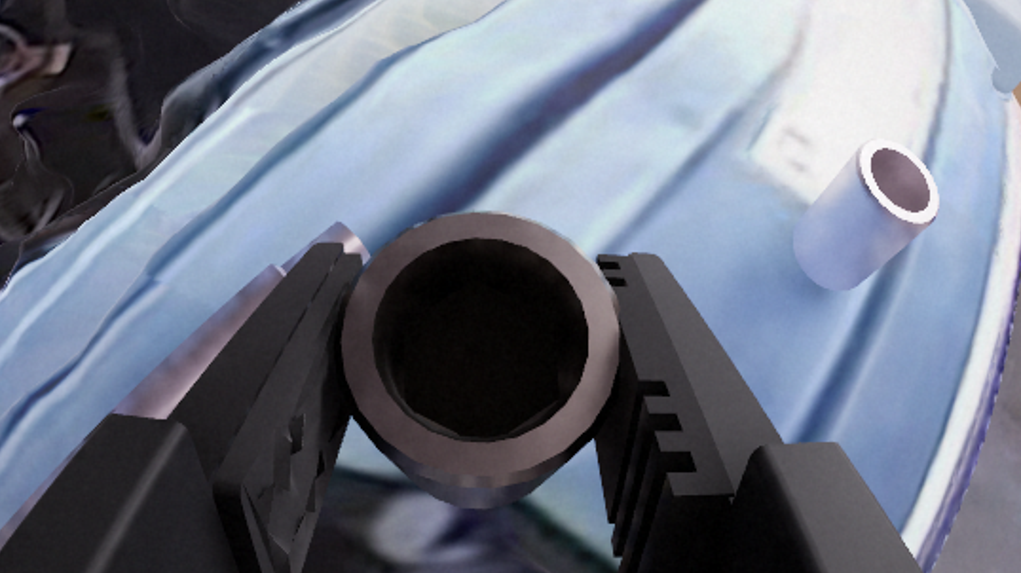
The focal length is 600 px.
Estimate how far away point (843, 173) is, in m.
0.122
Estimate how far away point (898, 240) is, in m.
0.116
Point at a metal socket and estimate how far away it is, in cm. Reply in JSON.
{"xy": [522, 336], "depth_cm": 5.9}
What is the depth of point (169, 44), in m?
0.258
